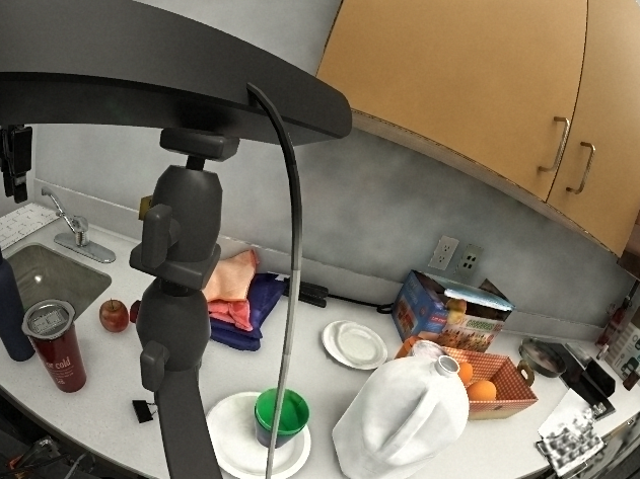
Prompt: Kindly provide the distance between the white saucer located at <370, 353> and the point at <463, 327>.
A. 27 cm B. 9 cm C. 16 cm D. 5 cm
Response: A.

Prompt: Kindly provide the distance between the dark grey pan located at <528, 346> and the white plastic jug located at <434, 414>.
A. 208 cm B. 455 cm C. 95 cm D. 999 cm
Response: C.

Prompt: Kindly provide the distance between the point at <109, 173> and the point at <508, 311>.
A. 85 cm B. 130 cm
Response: B.

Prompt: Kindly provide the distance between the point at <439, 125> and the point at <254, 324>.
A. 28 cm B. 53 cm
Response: B.

